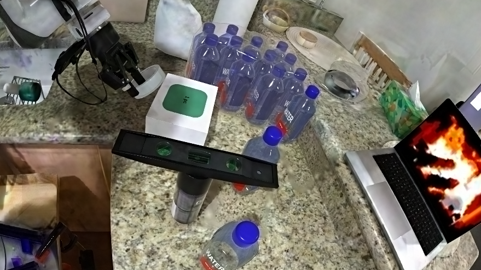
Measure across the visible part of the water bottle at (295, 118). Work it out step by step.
Real size ≈ 6.4 cm
Edge pixels: (284, 111), (305, 125)
Size in pixels = √((305 − 284)² + (125 − 111)²) = 25 px
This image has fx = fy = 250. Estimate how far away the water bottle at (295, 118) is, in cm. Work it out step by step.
Distance = focal length × real size / size in pixels = 250 × 6.4 / 25 = 64.0 cm
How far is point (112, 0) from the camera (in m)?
0.71
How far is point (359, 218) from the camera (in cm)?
46.7
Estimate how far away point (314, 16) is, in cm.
105.0
